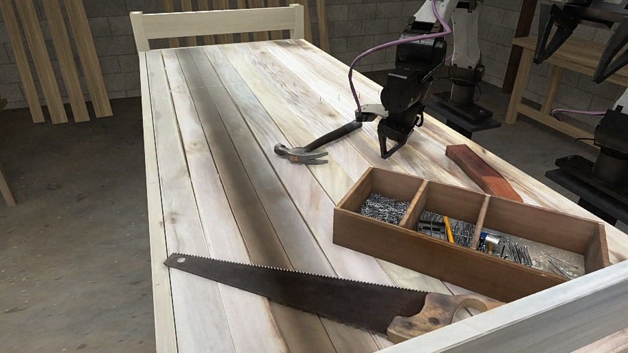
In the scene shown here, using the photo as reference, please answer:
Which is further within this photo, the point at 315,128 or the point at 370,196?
the point at 315,128

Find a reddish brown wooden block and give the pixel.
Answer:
[458,152]

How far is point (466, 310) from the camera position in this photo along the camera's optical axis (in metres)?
0.568

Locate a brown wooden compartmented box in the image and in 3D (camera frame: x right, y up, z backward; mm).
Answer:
[540,223], at (371, -77, -663)

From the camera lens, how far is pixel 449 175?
2.898 feet

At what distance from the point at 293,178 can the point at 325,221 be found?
0.553ft

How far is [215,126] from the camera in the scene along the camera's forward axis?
111.3 cm

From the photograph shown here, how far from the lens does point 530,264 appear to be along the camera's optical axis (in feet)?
2.085

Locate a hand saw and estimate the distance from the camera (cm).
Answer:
[389,320], 53.5 cm

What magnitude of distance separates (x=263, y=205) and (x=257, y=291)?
0.230 metres

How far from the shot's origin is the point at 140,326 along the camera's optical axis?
77.84 inches

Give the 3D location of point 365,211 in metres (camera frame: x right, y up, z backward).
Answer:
(0.094, -0.064, -0.740)

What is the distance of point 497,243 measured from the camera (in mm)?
645

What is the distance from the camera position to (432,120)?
115.1cm

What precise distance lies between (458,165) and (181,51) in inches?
55.14

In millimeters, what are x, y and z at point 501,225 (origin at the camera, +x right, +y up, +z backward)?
(323, -84, -699)

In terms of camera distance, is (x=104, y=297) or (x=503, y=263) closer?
(x=503, y=263)

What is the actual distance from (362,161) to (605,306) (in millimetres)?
576

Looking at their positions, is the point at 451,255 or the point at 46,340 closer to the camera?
the point at 451,255

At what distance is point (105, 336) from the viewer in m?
1.928
